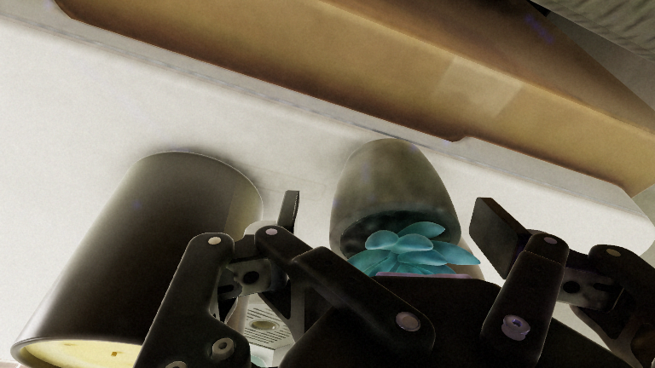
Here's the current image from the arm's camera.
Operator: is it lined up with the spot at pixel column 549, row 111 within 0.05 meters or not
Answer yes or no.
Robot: No.
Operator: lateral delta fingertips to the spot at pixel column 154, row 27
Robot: 0.120 meters to the left.
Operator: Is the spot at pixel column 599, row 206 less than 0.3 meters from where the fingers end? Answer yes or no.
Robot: Yes.
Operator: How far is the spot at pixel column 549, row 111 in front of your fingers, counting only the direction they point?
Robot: Around 0.052 meters.
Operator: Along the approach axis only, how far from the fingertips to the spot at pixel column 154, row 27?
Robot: Around 0.037 meters.
